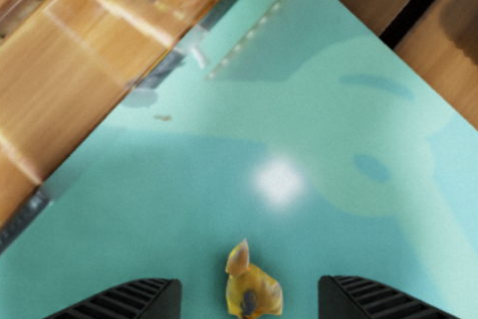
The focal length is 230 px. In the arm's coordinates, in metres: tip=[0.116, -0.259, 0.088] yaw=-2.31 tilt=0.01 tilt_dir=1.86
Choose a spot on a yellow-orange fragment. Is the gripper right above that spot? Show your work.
Yellow-orange fragment: pixel (249, 292)
Where the gripper would land: (249, 285)
Gap right in the picture ~ 0.000 m
Gap up in the picture ~ -0.003 m
Picture right, in the arm's axes = (cos(yaw), sin(yaw)) = (cos(-2.31), sin(-2.31)) = (-0.674, -0.739)
Picture up, in the arm's axes = (-sin(yaw), cos(yaw)) = (0.739, -0.674)
Move = gap right * picture right + gap up * picture up = 0.000 * (-0.674, -0.739) + (-0.003) * (0.739, -0.674) = (-0.002, 0.002) m
Goal = tip + move = (0.116, -0.259) + (-0.002, 0.002) = (0.114, -0.257) m
Distance to move = sqrt((-0.002)**2 + 0.002**2) = 0.003 m
Lined up (within 0.02 m)? 0.003 < 0.02, so yes
